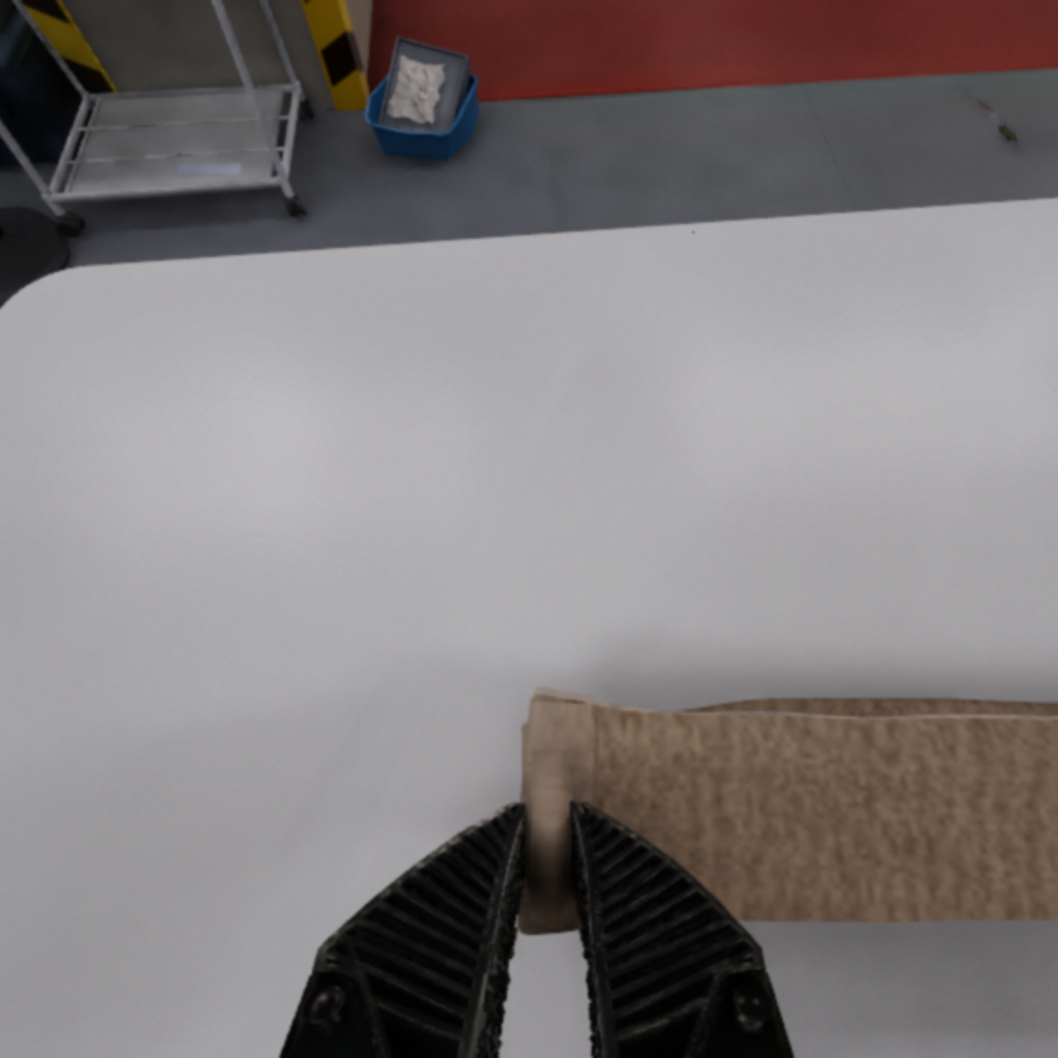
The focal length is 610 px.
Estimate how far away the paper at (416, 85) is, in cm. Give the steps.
True size ≈ 13.9 cm
Opposite edges: (409, 118), (422, 64)
Size in pixels = √((422 − 409)² + (118 − 64)²) = 56 px
Distance = focal length × true size ÷ size in pixels = 610 × 13.9 ÷ 56 = 151.4 cm
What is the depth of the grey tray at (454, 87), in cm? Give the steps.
True size ≈ 19.7 cm
Opposite edges: (387, 80), (464, 97)
Size in pixels = √((464 − 387)² + (97 − 80)²) = 79 px
Distance = focal length × true size ÷ size in pixels = 610 × 19.7 ÷ 79 = 152.1 cm
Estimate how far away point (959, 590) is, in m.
0.241
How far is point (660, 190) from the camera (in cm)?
153.7
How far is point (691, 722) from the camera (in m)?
0.166
